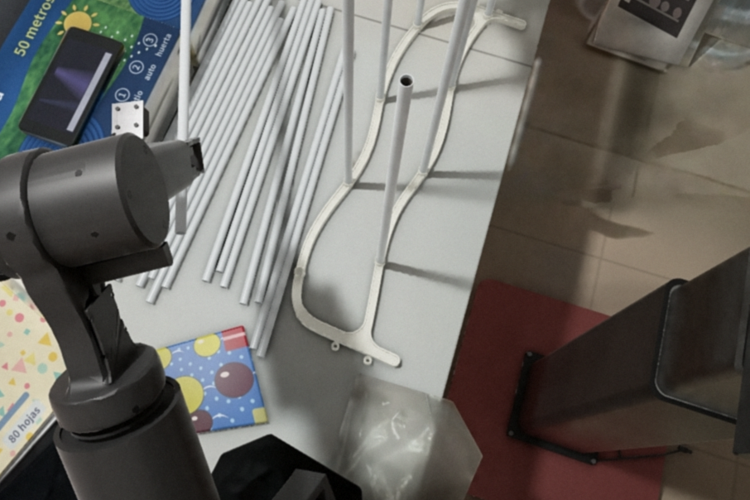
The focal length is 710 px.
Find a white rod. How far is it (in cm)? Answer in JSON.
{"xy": [185, 112], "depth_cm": 73.7}
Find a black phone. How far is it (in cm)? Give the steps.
Position in the image: (68, 88)
Edge pixels: (43, 73), (100, 101)
Size in pixels = √((100 - 43)² + (101 - 73)²) = 64 px
Actual size ≈ 8.9 cm
Distance from the camera = focal length × actual size / size in pixels = 710 × 8.9 / 64 = 98.7 cm
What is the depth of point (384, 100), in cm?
107.7
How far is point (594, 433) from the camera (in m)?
1.237
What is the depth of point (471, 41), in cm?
110.8
